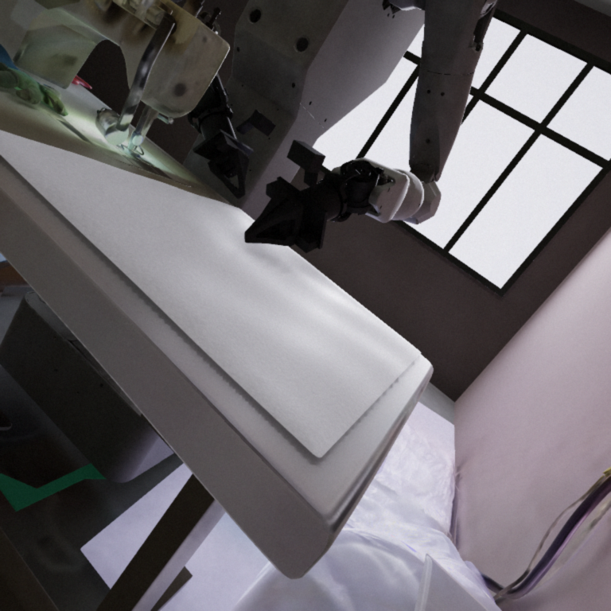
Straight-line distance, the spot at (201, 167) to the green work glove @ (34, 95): 0.401 m.
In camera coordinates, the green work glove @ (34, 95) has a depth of 0.570 m.
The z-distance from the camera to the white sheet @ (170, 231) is 0.452 m.
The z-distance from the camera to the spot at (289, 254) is 0.721 m.
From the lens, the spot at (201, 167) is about 0.948 m away.
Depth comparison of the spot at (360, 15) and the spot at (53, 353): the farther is the spot at (53, 353).
